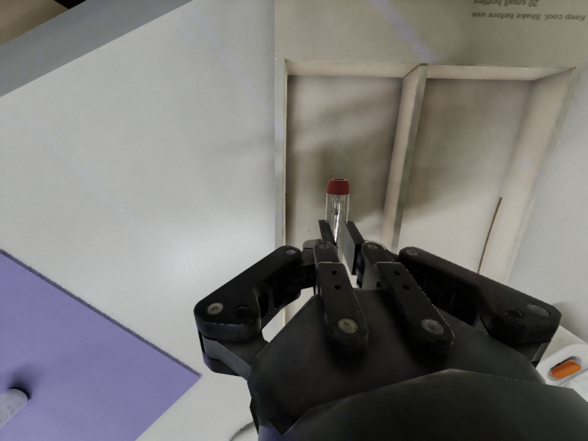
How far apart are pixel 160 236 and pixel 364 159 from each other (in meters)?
0.18

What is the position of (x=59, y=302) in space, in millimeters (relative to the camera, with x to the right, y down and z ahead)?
(-214, 75, 213)

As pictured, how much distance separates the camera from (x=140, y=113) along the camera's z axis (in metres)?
0.17

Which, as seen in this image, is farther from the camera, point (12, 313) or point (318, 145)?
point (12, 313)

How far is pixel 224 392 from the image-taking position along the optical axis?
250 millimetres

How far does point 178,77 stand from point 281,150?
0.296 ft

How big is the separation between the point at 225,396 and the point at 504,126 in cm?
35.3

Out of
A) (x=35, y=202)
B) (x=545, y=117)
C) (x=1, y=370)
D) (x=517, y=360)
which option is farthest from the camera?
(x=1, y=370)

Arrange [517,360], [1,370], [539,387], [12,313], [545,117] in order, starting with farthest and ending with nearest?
[1,370], [12,313], [545,117], [517,360], [539,387]

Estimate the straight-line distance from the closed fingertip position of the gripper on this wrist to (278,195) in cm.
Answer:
4.9

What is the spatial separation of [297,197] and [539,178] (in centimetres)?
16.4

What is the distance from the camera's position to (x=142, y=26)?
0.15 m

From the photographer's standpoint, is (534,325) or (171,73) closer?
(534,325)

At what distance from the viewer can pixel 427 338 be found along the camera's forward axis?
6.6 cm

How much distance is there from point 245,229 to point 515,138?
215 millimetres

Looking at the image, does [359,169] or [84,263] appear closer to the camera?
[359,169]

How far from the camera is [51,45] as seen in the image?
0.521 feet

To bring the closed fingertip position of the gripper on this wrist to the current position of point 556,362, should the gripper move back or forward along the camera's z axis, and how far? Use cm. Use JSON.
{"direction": "forward", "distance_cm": 2.1}

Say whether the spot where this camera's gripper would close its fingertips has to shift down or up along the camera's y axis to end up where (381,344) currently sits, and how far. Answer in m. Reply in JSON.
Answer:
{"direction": "down", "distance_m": 0.029}

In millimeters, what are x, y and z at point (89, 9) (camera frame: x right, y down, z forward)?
(-138, -142, 157)

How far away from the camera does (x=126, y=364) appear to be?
0.23 m

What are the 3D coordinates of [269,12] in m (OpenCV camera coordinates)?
(-0.016, -0.134, 0.150)

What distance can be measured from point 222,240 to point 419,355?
0.537 ft

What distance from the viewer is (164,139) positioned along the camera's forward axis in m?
0.17

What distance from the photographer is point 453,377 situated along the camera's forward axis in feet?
0.12

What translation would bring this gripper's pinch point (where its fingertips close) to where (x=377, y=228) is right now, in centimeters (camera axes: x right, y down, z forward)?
(3.9, -0.2, 2.1)

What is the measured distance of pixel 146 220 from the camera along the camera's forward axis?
0.632ft
